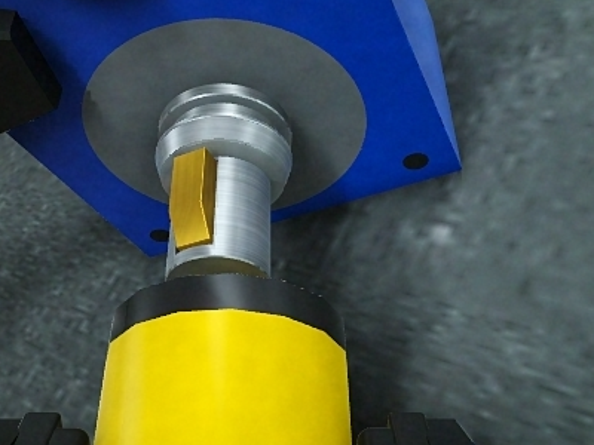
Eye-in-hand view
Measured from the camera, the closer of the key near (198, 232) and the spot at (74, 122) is the key near (198, 232).
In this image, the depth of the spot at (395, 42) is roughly 14 cm.
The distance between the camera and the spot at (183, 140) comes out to 14 cm.
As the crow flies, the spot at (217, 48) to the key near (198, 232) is 4 cm.
